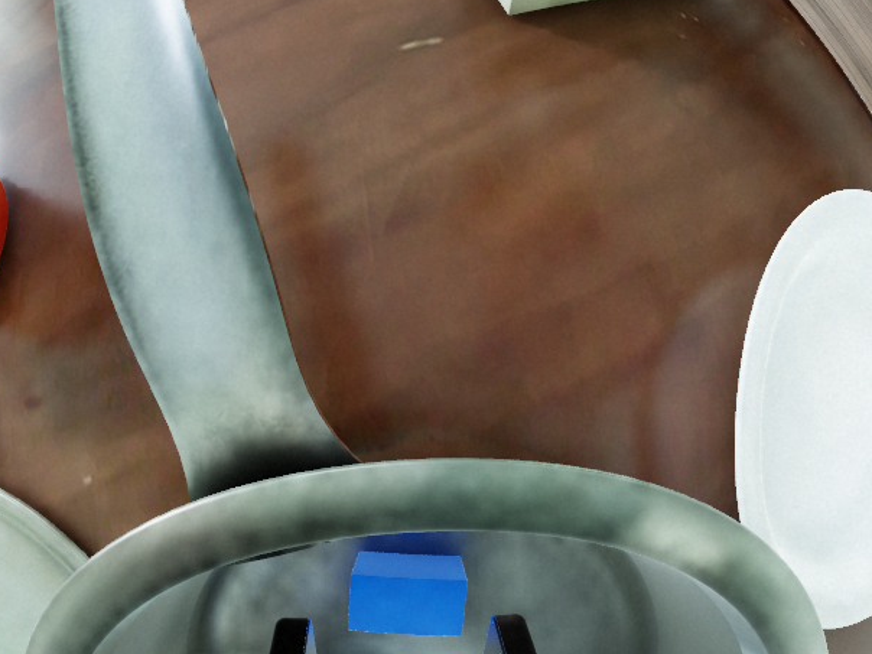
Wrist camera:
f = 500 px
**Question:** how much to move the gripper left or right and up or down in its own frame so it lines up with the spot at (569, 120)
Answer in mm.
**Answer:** Right: 58 mm, up: 115 mm

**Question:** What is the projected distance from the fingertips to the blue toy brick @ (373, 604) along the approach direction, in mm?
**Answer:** Roughly 16 mm

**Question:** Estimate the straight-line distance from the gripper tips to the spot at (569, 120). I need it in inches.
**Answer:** Roughly 6.1 in

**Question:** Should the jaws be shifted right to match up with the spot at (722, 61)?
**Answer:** Yes

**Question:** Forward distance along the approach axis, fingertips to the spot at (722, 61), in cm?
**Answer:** Roughly 9.1 cm

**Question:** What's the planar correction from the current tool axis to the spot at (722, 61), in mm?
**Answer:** Right: 131 mm, up: 149 mm

